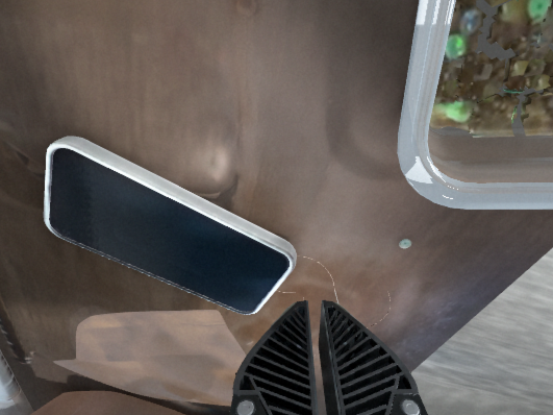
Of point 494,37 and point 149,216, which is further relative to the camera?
point 149,216

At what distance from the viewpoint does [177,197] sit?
6.78 inches

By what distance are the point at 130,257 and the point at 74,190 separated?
5.6 centimetres

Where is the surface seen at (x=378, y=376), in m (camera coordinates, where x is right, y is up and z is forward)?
(0.032, -0.053, 0.087)

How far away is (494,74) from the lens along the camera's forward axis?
0.119 meters

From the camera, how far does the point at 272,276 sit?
7.84 inches

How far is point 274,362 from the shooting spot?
9.1 cm

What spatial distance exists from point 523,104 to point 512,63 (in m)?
0.023

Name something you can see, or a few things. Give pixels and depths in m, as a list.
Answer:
- white-edged phone [122,204]: 0.181 m

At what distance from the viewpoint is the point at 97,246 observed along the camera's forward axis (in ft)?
0.671

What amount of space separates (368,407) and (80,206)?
19.2cm

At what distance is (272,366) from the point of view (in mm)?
91

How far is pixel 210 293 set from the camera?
0.713ft

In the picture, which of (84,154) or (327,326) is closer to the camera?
(327,326)

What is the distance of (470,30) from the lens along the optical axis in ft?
0.371

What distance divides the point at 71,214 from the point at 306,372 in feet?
0.594

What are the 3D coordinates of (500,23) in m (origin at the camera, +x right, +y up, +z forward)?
(0.087, 0.071, 0.110)

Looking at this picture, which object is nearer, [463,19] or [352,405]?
[352,405]
